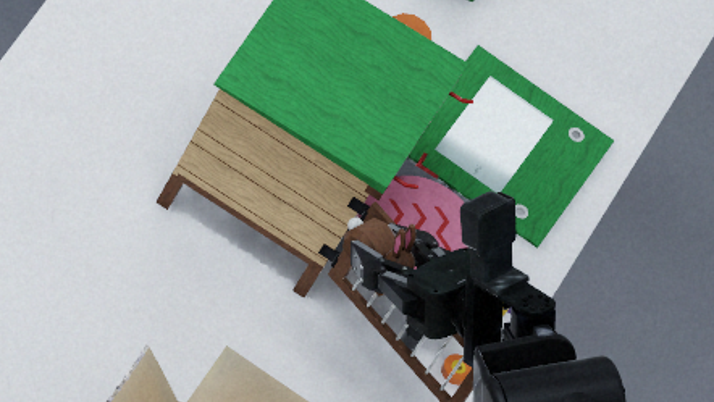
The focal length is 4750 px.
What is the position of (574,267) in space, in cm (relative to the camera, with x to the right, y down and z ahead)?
(26.8, 8.2, 586.8)

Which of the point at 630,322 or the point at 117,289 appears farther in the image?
the point at 630,322

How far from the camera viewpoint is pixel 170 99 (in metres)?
4.779

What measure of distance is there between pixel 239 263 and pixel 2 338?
275 mm

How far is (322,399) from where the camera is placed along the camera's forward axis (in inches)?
182.75

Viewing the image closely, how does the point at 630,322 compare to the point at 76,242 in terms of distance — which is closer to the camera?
the point at 76,242

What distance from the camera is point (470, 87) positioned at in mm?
4913

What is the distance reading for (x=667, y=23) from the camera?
5058mm

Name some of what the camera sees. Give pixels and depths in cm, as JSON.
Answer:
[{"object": "hutch", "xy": [294, 149], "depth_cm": 455.3}, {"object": "rabbit", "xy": [375, 233], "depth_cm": 448.2}]

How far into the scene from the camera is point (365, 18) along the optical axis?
463.8 centimetres

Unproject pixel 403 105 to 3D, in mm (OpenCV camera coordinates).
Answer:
(44, -92, 4590)

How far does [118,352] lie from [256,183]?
21.2 cm

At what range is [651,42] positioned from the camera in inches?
198.27

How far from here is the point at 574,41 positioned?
5.001m

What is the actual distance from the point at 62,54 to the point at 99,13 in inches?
2.76

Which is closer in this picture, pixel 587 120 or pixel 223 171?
pixel 223 171

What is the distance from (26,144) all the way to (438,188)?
0.412m

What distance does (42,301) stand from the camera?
4593 mm
